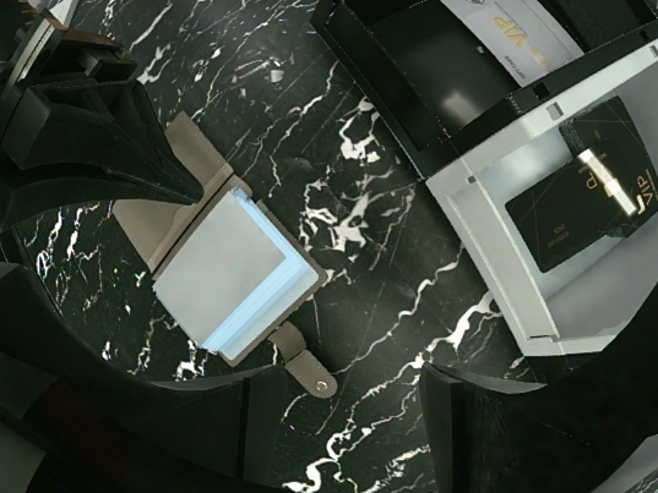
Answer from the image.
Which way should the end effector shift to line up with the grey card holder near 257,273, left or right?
left
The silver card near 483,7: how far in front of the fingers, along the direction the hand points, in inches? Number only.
5.6
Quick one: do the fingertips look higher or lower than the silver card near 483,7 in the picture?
lower
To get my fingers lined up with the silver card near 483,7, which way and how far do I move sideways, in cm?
right by 8.4
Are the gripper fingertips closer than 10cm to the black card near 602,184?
no
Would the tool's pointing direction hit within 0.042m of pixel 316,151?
no
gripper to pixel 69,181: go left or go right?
left
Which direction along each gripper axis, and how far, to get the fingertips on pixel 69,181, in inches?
left by 4.5 / up by 3.0 / forward by 0.3
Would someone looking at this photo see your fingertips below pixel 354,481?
no
